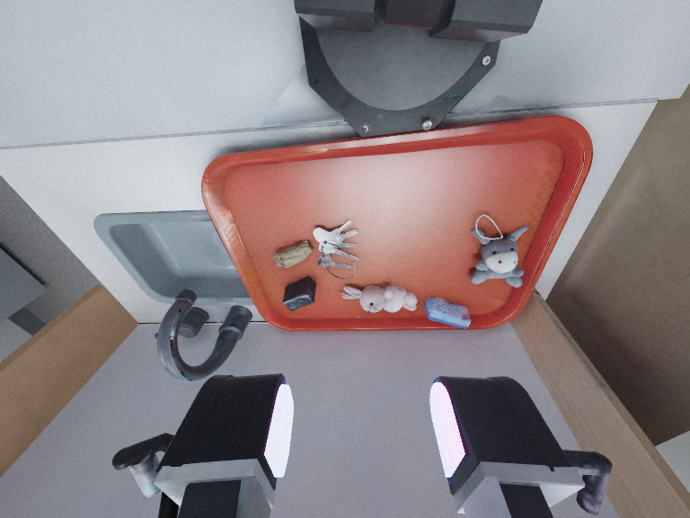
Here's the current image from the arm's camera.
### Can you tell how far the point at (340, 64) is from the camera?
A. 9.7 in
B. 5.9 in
B

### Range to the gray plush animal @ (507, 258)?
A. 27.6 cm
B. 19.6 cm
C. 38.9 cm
A

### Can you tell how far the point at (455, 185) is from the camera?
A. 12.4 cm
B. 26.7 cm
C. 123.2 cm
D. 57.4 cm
B

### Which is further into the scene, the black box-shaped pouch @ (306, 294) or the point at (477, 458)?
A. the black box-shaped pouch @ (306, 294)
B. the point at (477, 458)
A

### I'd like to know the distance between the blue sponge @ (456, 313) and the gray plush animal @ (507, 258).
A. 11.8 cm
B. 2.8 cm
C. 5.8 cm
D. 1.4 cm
A

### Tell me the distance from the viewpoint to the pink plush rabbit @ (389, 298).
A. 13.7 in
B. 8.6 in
A

